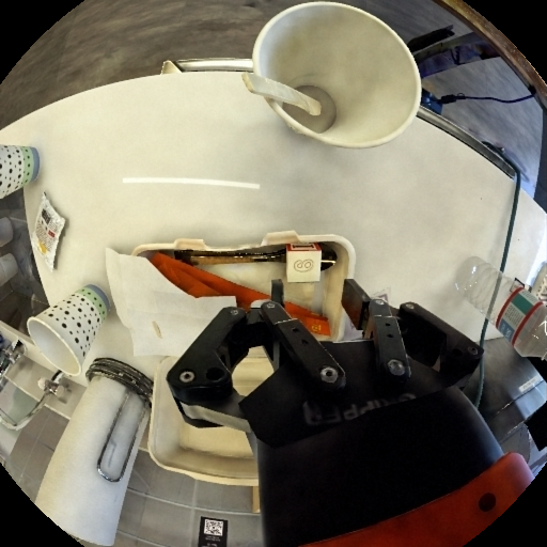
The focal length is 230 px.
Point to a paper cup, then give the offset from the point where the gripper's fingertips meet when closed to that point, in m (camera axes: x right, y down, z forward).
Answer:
[73, 314], offset (-0.260, 0.035, 0.021)

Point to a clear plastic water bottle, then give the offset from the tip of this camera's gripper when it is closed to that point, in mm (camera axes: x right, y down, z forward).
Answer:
(522, 308), offset (246, 25, -29)

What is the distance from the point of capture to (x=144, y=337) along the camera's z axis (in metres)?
0.255

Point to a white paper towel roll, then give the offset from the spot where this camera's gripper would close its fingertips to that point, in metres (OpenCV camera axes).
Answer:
[78,433], offset (-0.323, 0.228, 0.024)

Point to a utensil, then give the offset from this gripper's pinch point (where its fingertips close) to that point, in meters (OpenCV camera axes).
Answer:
(225, 259), offset (-0.077, -0.028, 0.061)

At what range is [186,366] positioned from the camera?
2.94 inches

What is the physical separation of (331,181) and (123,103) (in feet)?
0.783

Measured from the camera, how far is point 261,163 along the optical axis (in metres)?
0.199

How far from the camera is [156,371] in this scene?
0.249m

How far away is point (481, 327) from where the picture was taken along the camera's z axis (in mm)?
321

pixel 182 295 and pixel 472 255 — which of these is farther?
pixel 472 255

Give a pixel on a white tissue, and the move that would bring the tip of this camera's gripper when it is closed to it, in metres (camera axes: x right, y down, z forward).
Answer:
(180, 329), offset (-0.141, 0.055, 0.086)

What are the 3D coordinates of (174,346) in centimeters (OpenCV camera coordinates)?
(-12.6, 9.4, 26.4)

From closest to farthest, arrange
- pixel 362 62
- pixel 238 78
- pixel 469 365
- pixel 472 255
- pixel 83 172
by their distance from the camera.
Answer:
1. pixel 469 365
2. pixel 362 62
3. pixel 238 78
4. pixel 83 172
5. pixel 472 255

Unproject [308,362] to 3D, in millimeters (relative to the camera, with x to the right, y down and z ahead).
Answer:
(12, 31, 74)

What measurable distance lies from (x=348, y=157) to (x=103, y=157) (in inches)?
10.41

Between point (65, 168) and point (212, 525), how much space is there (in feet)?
1.993

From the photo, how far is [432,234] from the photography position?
0.765 feet

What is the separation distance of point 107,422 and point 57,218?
1.015ft

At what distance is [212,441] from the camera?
0.235 meters

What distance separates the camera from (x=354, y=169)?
0.202 metres

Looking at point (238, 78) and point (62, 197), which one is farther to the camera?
point (62, 197)
